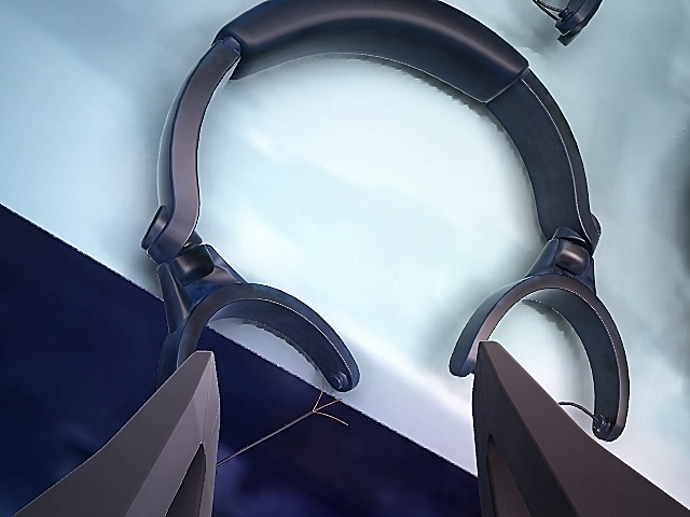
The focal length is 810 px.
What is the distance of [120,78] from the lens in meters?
0.27

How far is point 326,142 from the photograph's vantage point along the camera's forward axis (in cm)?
29.7

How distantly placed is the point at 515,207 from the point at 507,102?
0.04 metres

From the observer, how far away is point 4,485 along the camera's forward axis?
90.5 cm

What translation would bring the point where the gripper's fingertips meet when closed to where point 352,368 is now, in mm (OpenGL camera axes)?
(2, -17, -134)

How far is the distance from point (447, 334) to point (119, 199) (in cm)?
12.6

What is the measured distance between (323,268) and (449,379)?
61 mm

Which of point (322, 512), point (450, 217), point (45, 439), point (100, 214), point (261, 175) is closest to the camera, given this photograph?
point (100, 214)

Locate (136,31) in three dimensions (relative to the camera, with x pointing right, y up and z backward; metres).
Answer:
(-0.072, 0.078, -0.279)

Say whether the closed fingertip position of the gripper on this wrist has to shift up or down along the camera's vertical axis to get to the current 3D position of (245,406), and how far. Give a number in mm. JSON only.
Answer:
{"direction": "down", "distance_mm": 169}

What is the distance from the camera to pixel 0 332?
3.084ft

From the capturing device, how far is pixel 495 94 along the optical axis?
0.31 metres

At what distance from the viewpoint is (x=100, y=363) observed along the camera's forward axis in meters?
0.97

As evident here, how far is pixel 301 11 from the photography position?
0.27 metres

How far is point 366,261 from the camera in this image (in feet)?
0.96

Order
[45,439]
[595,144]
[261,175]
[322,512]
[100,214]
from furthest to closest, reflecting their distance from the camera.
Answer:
[322,512] → [45,439] → [595,144] → [261,175] → [100,214]

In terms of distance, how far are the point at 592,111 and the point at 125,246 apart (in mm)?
207

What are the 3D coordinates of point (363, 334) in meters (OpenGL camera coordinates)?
(0.007, -0.027, -0.285)

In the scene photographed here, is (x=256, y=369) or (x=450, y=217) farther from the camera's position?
(x=256, y=369)

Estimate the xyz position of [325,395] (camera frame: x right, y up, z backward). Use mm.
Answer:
(-26, -182, -1069)

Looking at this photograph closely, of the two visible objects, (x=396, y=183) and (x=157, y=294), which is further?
(x=396, y=183)

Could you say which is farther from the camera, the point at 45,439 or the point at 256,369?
the point at 256,369

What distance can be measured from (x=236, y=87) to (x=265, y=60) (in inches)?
0.77

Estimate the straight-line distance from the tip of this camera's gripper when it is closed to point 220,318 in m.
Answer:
0.13

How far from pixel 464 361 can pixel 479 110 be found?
11.0 centimetres

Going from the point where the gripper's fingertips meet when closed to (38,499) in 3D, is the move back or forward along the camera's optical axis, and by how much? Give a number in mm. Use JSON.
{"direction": "back", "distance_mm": 46}

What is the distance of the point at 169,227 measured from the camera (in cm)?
24.2
